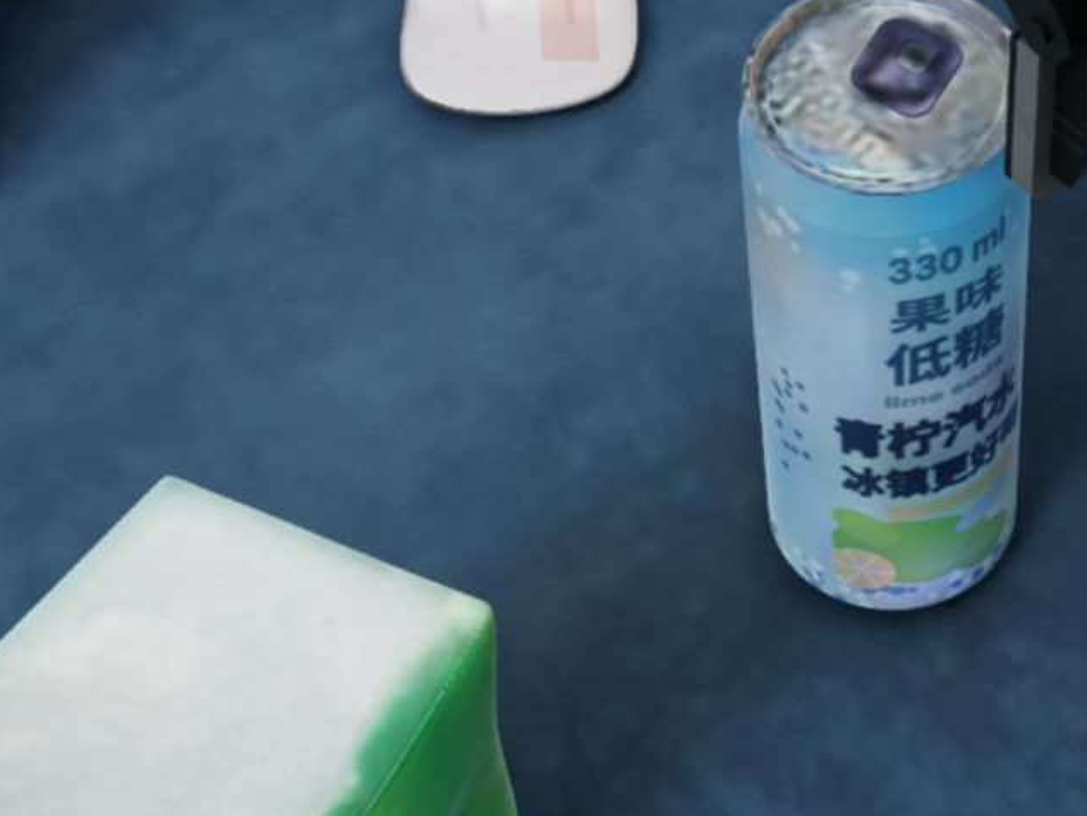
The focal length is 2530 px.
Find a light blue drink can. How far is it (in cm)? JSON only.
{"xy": [831, 114], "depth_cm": 46.7}
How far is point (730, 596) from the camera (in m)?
0.567
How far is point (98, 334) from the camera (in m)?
0.633
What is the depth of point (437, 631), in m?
0.422
